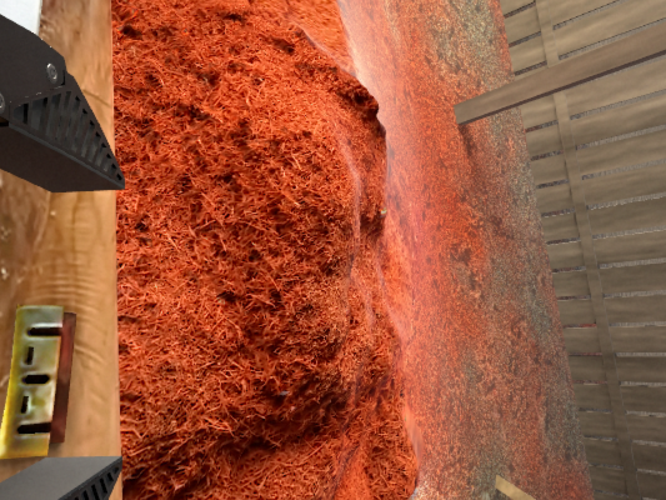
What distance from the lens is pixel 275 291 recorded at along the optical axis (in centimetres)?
83.9

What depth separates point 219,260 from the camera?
86.7 cm

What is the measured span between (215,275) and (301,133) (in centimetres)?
28.1

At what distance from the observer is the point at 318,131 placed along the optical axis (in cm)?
86.6

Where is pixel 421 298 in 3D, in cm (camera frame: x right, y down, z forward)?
(29.7, 16.2, 174.0)

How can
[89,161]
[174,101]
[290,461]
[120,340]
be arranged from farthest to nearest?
[290,461] → [174,101] → [120,340] → [89,161]

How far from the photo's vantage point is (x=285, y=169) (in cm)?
84.5

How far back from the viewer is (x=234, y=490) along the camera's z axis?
3.068 feet

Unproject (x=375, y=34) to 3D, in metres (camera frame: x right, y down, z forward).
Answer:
(0.138, -0.705, 1.689)

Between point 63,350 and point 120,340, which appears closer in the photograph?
point 63,350

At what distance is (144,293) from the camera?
831mm

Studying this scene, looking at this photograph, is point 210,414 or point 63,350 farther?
point 210,414

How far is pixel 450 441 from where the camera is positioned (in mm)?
1900

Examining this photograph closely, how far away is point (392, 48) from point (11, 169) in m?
1.94

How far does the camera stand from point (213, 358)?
853mm

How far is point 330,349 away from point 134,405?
1.089 feet

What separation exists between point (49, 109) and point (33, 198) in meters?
0.18
